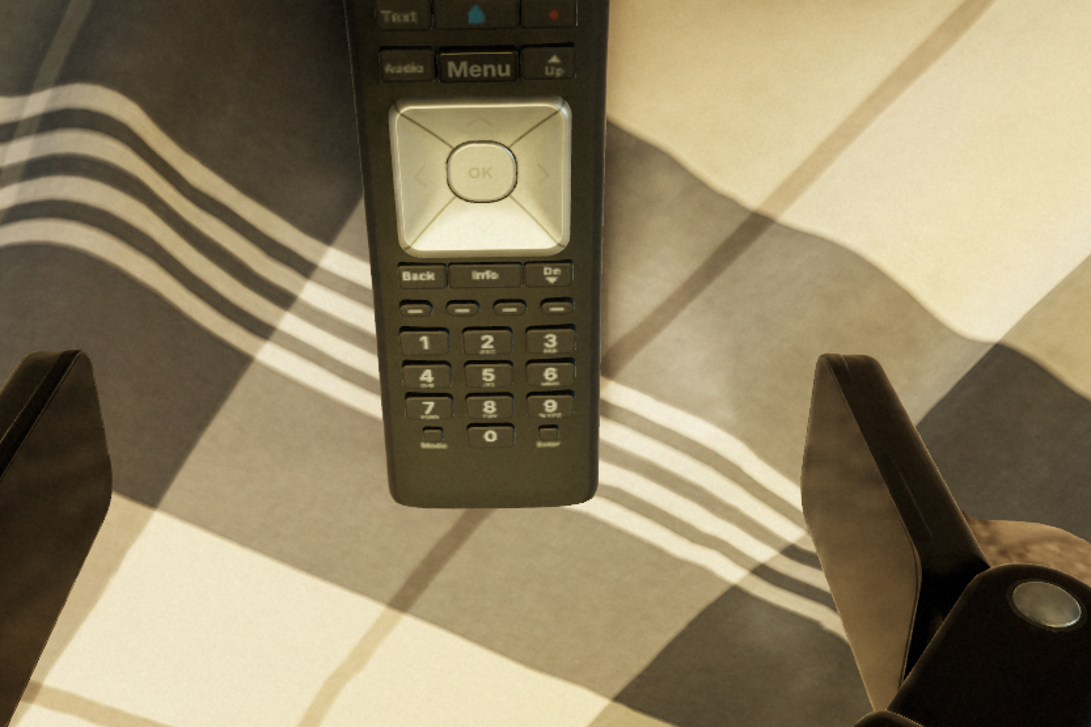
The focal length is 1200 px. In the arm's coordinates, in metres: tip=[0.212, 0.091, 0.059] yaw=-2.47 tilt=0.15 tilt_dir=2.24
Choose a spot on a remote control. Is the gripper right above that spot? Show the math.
Remote control: pixel (515, 12)
Spot straight below the gripper: (471, 81)
Offset right in the image ≈ 0.008 m
Offset up in the image ≈ 0.013 m
Image right, in the arm's axes = (cos(yaw), sin(yaw)) = (cos(-2.47), sin(-2.47)) = (-0.783, -0.622)
Image up, in the arm's axes = (-sin(yaw), cos(yaw)) = (0.622, -0.783)
Move = offset right × image right + offset up × image up = 0.008 × (-0.783, -0.622) + 0.013 × (0.622, -0.783) = (0.002, -0.015) m
Target = tip + move = (0.212, 0.091) + (0.002, -0.015) = (0.214, 0.076) m
Length of the move = √(0.002² + (-0.015)²) = 0.015 m
Lined up (within 0.02 m)? 0.015 < 0.02, so yes
